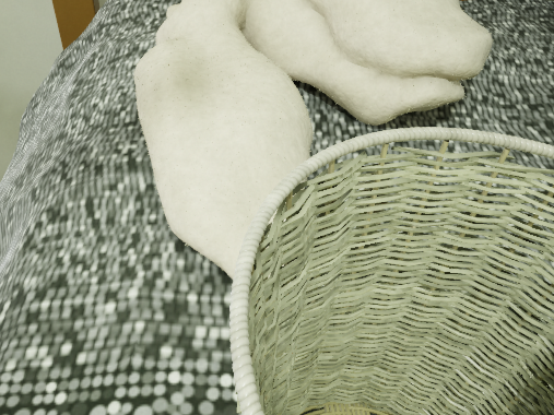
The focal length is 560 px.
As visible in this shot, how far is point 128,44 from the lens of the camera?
0.85 m

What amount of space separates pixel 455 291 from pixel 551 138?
1.571 ft

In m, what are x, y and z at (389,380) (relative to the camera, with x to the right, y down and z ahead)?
(0.090, 0.138, 0.452)

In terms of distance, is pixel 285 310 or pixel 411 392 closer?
pixel 285 310

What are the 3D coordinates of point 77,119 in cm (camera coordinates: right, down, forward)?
(-27.5, -12.1, 76.1)

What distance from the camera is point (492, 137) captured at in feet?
1.02

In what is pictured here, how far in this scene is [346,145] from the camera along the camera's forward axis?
28.5cm

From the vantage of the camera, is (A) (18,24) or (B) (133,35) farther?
(A) (18,24)

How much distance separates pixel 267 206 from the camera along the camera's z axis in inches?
9.69

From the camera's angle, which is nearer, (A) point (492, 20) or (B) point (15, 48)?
(A) point (492, 20)

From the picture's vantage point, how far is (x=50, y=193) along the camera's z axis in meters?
0.66

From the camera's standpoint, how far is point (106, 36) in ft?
2.96

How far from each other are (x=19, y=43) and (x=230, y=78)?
0.80 meters

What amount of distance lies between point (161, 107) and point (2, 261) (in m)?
0.29

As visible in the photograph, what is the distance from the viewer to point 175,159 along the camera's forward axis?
0.58 meters

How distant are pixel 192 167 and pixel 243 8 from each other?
0.973 ft

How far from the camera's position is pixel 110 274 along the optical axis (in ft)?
1.82

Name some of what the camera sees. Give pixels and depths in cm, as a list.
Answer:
- wicker basket (305, 335): 37.4 cm
